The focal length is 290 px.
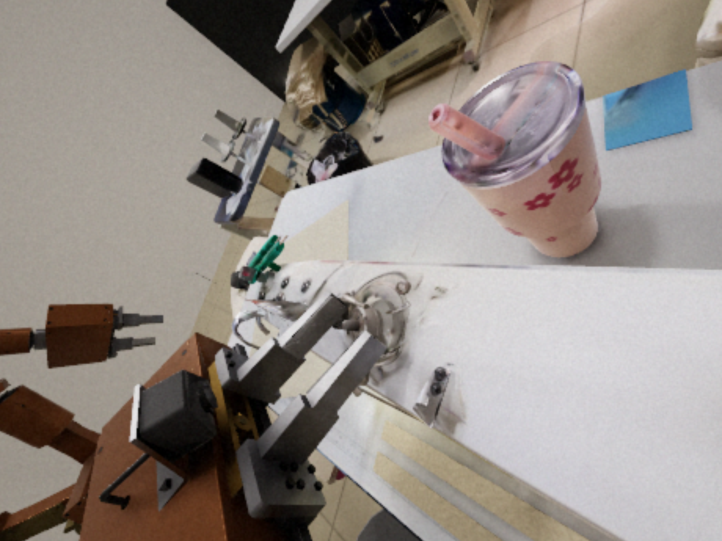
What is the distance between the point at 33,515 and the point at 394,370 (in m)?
0.689

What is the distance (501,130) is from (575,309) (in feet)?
0.491

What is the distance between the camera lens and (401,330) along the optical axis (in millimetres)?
155

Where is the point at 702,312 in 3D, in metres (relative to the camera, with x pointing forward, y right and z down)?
(0.084, 0.102, 0.013)

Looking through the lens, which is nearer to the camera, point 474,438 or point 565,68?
point 474,438

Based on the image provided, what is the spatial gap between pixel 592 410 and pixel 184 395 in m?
0.146

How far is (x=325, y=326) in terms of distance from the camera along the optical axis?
16.6 centimetres

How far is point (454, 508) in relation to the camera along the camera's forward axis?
302 mm

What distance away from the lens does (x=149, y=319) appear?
60.4cm

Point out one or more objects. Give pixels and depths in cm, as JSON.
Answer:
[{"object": "tumbler straw", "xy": [482, 140], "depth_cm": 18.6}, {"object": "beige flat strip", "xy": [545, 529], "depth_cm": 24.8}, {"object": "pink tumbler", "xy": [542, 203], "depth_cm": 20.7}, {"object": "blue paper note", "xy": [630, 116], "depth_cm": 30.7}]

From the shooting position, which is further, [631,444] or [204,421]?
[204,421]

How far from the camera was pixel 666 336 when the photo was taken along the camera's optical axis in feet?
0.285

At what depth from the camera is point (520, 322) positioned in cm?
11.7

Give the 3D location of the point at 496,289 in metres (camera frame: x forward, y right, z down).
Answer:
(0.130, 0.062, 0.009)

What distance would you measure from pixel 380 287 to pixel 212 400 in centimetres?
10.1

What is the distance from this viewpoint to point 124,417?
0.181 metres

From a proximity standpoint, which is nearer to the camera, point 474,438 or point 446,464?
point 474,438

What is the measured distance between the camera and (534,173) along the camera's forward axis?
7.16 inches
